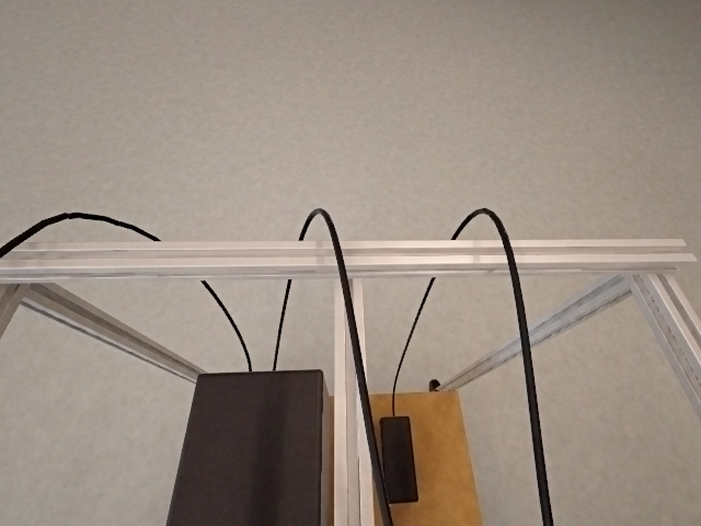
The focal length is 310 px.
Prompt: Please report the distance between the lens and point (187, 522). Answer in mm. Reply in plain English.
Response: 335 millimeters or so.

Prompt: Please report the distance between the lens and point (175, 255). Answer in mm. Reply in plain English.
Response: 215 millimeters or so.

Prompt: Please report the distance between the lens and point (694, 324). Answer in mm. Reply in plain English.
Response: 210 millimeters or so.

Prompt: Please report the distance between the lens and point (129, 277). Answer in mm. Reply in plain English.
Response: 215 millimeters or so.

